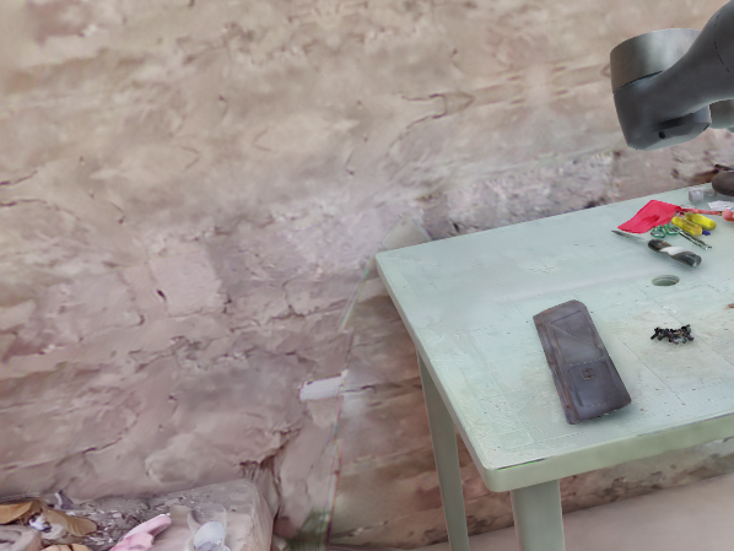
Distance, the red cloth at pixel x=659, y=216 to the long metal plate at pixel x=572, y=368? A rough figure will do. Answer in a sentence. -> Going straight from the red cloth at pixel x=659, y=216 to the long metal plate at pixel x=572, y=368 covers 0.6 m.
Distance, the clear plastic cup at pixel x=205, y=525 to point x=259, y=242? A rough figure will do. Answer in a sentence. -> Going straight from the clear plastic cup at pixel x=205, y=525 to point x=259, y=242 covers 0.5 m.
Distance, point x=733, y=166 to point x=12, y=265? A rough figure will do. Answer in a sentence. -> Going straight from point x=733, y=166 to point x=12, y=265 covers 1.4 m.
